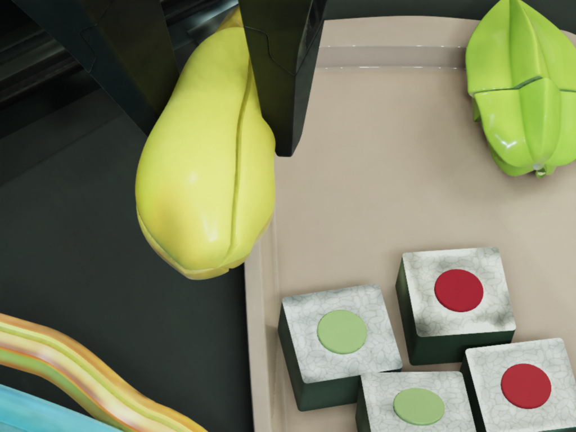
Between the yellow toy located at 229,175 and the green toy located at 537,126, the one more in the foreground is the yellow toy.
Checking the point at 283,139 against the point at 551,106, the one with less depth is the point at 283,139.
The range from the camera to the point at 37,317 is 77.1 centimetres.
Measured from the camera, the white-topped block located at 320,370 is 74.0 centimetres away.
